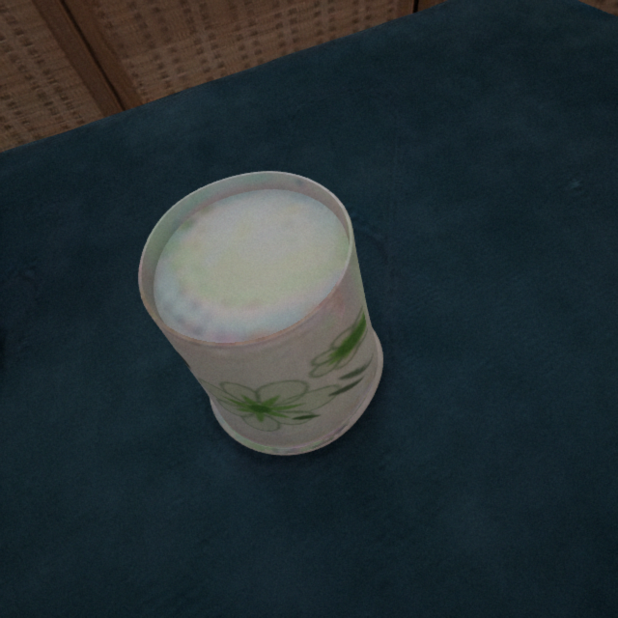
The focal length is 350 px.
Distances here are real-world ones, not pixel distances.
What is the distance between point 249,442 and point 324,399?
0.05 m

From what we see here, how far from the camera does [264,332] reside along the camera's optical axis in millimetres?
80

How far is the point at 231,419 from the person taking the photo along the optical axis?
0.405 feet

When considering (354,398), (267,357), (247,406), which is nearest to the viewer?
(267,357)

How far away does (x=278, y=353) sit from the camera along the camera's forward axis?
7.8 cm

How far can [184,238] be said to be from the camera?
97 millimetres

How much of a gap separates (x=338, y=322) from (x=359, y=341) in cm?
2.3

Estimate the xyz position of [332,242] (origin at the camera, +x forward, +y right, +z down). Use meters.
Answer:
(0.091, 0.006, -0.017)

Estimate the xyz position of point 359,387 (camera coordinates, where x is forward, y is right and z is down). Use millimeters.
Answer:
(126, 18, 28)

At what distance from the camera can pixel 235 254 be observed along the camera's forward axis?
93 millimetres

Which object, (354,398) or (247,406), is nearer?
(247,406)

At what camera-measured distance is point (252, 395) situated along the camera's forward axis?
0.306 feet

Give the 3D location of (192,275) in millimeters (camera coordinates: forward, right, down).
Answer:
(91, -30, -9)

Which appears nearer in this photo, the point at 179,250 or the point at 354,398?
the point at 179,250

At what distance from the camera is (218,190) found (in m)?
0.10

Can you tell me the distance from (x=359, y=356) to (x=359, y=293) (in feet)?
0.08

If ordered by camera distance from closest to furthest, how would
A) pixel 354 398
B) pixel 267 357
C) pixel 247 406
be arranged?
1. pixel 267 357
2. pixel 247 406
3. pixel 354 398

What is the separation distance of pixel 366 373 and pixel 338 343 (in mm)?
40

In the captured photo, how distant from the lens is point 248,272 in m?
0.09

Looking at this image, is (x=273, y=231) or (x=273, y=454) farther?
(x=273, y=454)

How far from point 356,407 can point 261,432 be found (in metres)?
0.04

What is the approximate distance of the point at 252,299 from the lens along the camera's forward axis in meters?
0.09

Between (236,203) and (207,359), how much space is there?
0.157 feet
